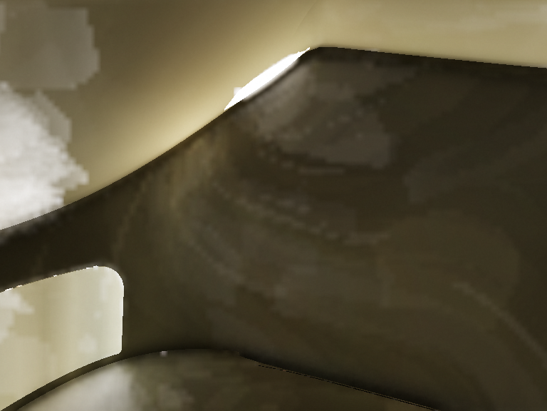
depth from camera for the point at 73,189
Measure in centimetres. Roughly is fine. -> 14 centimetres
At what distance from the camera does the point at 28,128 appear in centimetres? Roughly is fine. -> 8 centimetres
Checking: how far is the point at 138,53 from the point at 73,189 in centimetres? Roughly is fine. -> 7 centimetres
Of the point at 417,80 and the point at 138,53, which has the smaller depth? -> the point at 138,53
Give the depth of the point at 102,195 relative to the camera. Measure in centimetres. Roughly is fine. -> 16 centimetres
